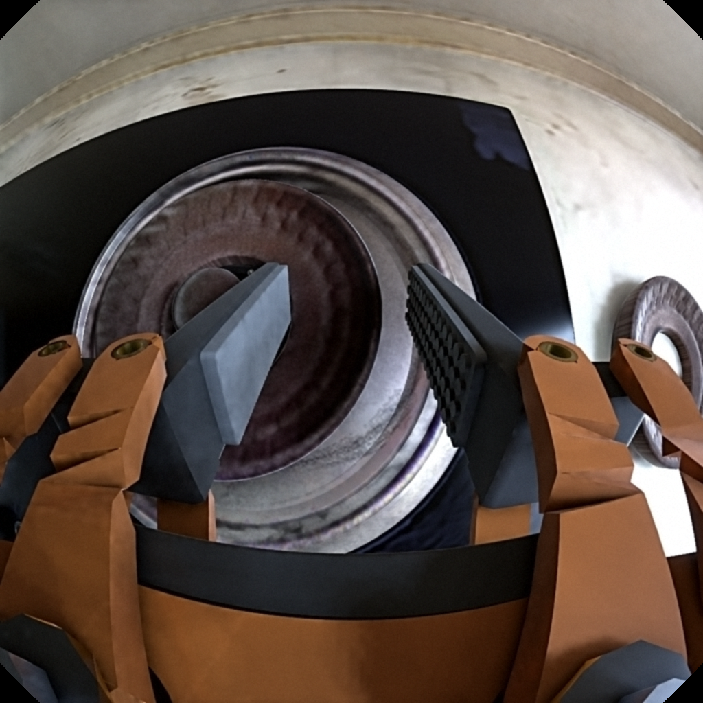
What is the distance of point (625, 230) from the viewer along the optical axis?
0.522ft

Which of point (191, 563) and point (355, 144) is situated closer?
point (191, 563)

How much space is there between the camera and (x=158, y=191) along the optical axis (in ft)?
0.46

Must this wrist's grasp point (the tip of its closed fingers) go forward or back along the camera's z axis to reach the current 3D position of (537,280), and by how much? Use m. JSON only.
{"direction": "forward", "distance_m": 0.034}

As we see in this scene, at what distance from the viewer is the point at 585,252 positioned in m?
0.15

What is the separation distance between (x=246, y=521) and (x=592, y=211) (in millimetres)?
266

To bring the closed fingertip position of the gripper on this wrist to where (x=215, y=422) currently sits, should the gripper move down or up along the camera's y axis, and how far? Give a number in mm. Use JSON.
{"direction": "down", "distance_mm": 33}

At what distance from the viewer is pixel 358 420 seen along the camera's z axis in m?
0.13

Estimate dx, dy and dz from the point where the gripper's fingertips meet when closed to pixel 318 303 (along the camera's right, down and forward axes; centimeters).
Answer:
(-1.1, 0.2, 0.9)

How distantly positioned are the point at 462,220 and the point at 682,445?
0.15 meters

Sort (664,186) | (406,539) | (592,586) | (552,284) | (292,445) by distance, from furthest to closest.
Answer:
(664,186) → (552,284) → (406,539) → (292,445) → (592,586)

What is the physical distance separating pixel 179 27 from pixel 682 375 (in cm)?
50.2

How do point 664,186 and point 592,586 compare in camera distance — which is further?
point 664,186

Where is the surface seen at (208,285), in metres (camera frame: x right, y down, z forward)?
(-0.049, -0.022, 0.102)

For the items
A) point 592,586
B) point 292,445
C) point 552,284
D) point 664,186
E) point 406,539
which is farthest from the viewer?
point 664,186

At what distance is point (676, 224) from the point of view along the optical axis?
0.539 ft

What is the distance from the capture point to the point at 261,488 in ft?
0.41

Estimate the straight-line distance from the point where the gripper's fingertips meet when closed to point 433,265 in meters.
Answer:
0.05

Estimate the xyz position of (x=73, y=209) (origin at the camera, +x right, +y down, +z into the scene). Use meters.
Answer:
(-0.197, -0.101, 0.153)

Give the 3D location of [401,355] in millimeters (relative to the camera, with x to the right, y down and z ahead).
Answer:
(21, 2, 134)

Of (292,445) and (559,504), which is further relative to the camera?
(292,445)

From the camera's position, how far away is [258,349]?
72 mm

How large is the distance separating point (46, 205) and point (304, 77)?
0.23m

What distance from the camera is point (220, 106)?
0.17 m

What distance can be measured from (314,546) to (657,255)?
0.945 feet

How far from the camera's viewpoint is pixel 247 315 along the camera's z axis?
6.4 cm

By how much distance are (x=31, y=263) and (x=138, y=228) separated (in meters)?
0.11
